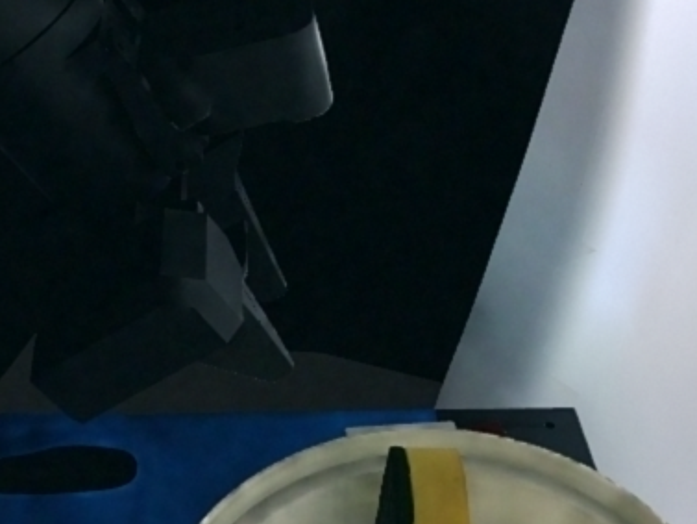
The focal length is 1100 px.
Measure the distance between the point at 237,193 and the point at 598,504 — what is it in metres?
0.210

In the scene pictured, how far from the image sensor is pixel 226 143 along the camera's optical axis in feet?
1.366

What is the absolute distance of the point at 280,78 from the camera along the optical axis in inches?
13.54

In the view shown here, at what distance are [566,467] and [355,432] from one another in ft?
0.309

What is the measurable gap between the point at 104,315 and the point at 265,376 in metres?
0.113

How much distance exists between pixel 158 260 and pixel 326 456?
0.204 m

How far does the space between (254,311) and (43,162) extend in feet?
0.288

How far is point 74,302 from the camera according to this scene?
1.054ft

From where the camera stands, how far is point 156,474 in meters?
0.540

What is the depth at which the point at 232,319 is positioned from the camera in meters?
0.315

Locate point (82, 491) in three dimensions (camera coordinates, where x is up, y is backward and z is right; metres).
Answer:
(-0.106, -0.530, -0.125)

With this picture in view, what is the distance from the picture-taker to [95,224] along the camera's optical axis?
36.8 cm

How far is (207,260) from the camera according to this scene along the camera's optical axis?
317mm

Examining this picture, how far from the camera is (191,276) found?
0.308 meters

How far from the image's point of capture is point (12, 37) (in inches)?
12.76

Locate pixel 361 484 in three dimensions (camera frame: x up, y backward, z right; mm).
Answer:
(-97, -495, 6)

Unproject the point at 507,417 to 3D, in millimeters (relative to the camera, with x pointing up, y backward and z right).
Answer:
(-81, -588, 84)
